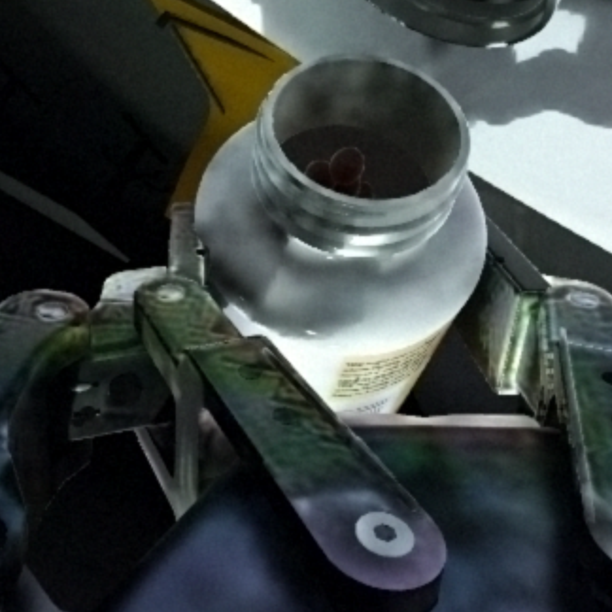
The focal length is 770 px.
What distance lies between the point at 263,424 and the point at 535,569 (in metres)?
0.030

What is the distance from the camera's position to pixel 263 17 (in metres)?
0.198

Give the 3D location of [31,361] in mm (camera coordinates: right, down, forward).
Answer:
(-37, 8, 100)

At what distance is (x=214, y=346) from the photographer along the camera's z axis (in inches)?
3.97

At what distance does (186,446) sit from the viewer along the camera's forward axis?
10.6 centimetres

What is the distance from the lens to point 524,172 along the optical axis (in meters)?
0.210

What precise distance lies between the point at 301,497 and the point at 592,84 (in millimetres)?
116

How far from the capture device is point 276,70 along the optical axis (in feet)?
3.592

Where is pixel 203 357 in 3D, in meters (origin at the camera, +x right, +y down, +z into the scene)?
(-0.013, 0.006, 0.098)

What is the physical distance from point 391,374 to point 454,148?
0.046m

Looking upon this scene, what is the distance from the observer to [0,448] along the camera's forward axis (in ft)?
0.280

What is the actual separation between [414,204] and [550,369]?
30 millimetres

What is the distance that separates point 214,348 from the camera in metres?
0.101

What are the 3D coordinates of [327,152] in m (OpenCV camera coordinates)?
(0.005, -0.035, 0.176)

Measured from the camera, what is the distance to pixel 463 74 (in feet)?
0.583

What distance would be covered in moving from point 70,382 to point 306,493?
49mm

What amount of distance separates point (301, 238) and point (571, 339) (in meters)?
0.043

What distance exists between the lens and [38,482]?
4.27 inches
